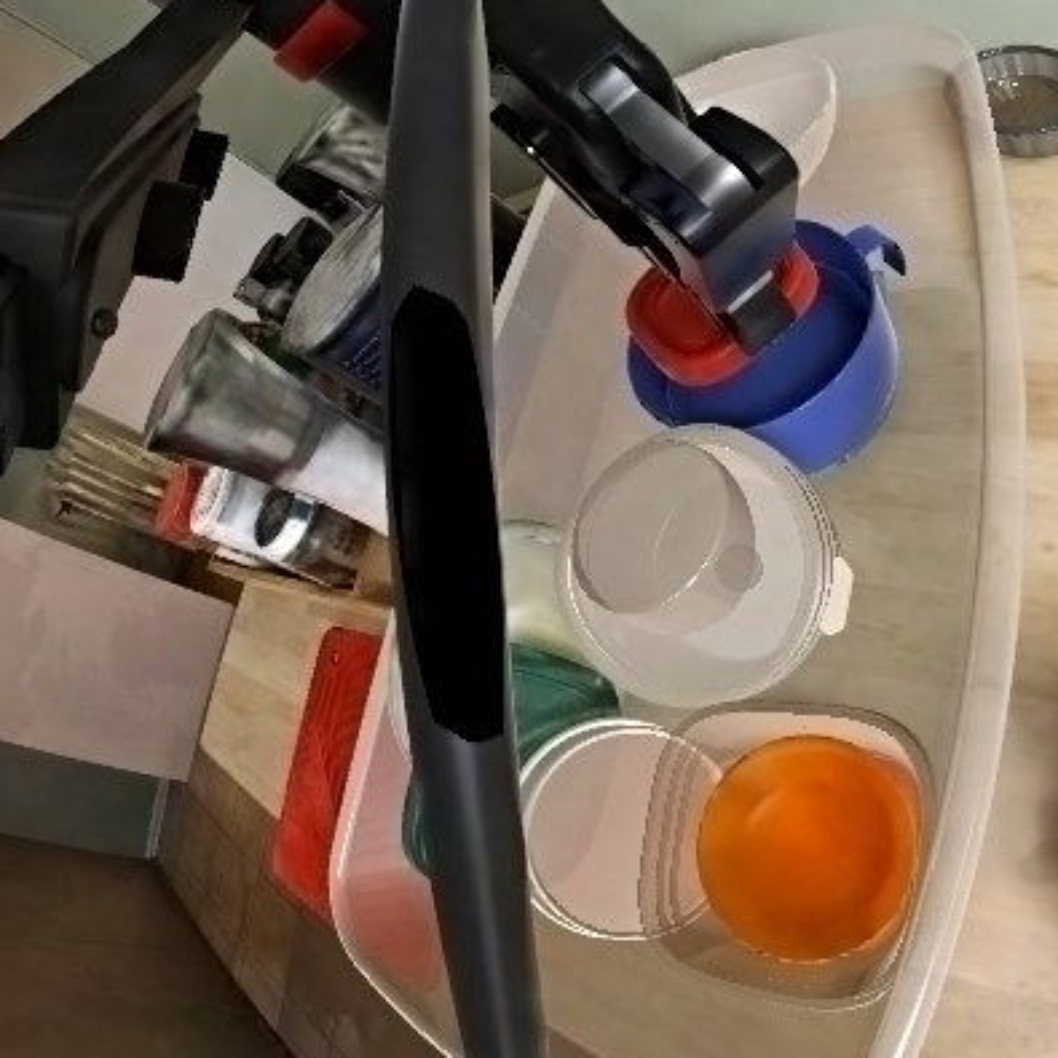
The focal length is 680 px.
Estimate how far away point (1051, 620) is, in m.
0.198
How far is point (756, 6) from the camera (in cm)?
28.2
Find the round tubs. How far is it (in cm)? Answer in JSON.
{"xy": [692, 598], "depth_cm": 19.7}
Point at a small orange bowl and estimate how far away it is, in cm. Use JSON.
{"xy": [778, 877], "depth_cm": 21.3}
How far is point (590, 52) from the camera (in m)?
0.097
